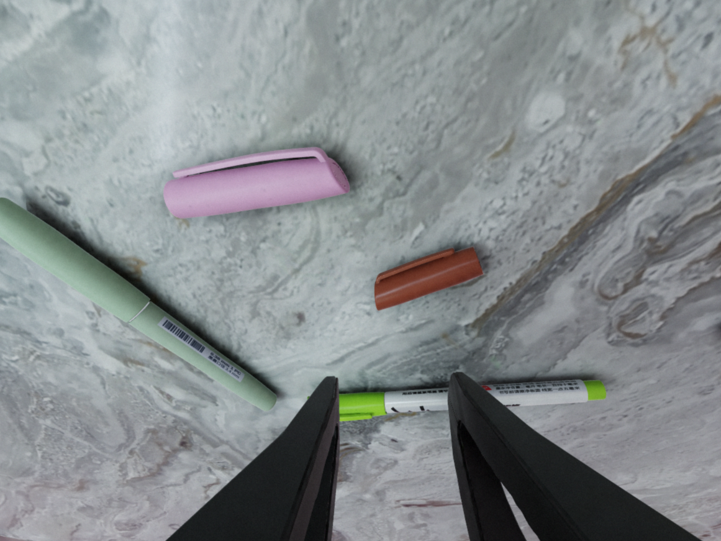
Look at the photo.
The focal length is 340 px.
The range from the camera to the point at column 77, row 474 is 27.1 centimetres.
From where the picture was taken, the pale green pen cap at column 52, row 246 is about 12.9 centimetres away.
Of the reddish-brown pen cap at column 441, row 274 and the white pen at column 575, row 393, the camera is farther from the white pen.
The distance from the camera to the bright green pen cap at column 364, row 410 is 16.8 centimetres.
